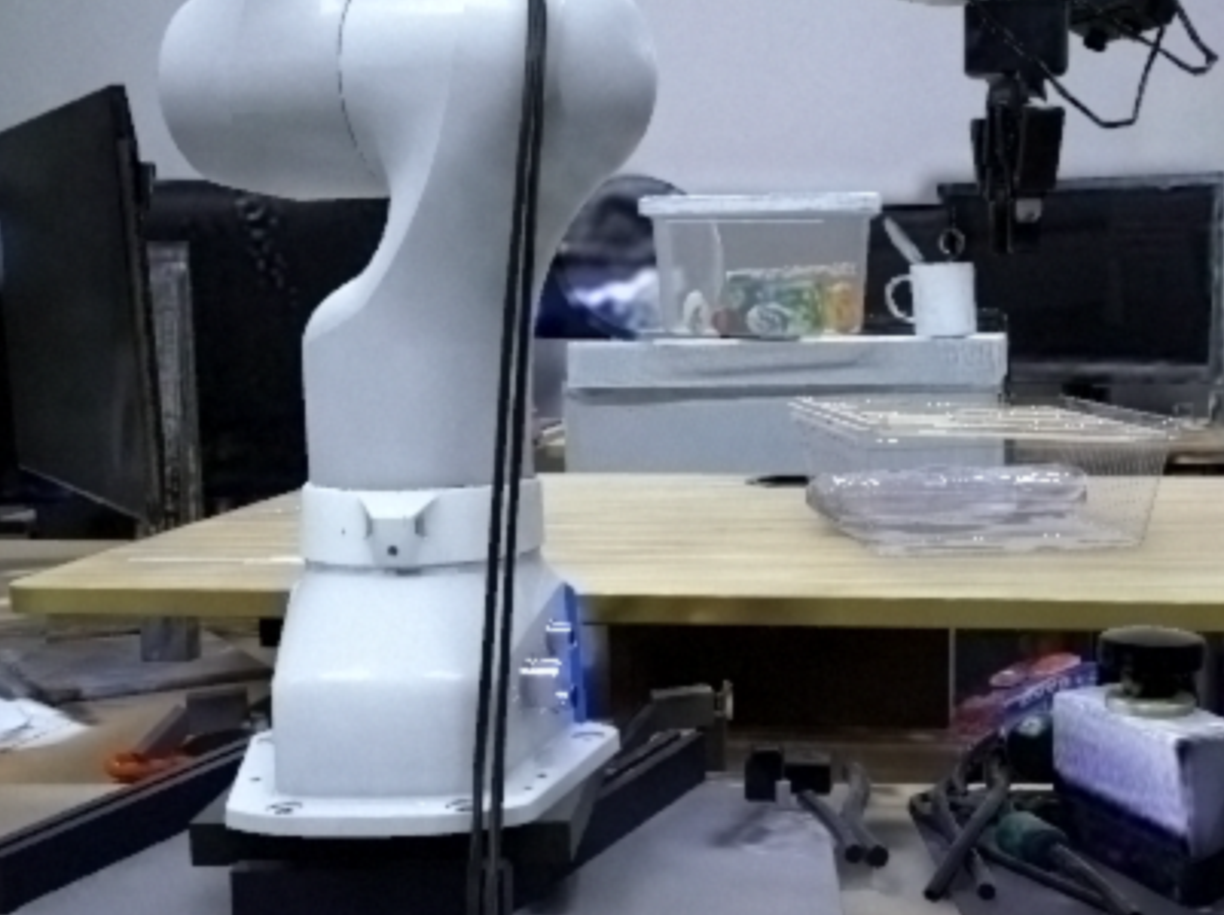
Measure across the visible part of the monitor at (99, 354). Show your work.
Real span ≈ 33.7 cm
Endpoints: (75, 100), (115, 509)
Span in pixels = √((115 - 75)² + (509 - 100)²) = 411 px
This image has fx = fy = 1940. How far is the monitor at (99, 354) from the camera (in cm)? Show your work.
Depth = focal length × real span / span in pixels = 1940 × 33.7 / 411 = 159.1 cm
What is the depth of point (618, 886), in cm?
91.8
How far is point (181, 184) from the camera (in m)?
2.11
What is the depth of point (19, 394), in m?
1.94
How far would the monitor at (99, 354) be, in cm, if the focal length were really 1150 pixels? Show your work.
Depth = focal length × real span / span in pixels = 1150 × 33.7 / 411 = 94.3 cm
